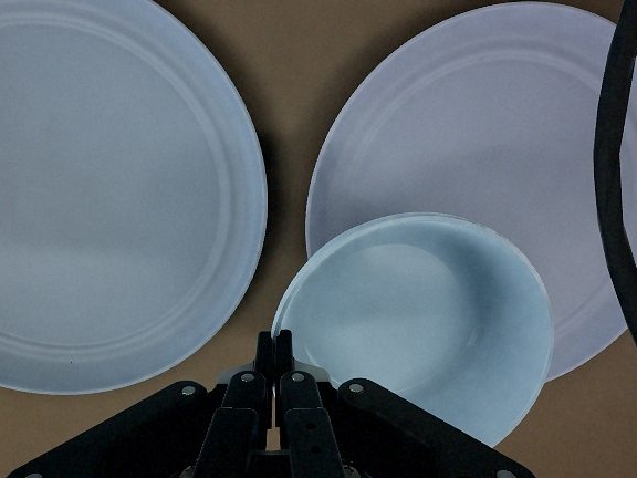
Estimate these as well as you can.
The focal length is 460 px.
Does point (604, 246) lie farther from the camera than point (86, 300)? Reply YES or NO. NO
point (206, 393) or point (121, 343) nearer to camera point (206, 393)
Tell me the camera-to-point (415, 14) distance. 9.9 in
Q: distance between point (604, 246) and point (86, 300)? 9.9 in
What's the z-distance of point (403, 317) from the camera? 9.1 in
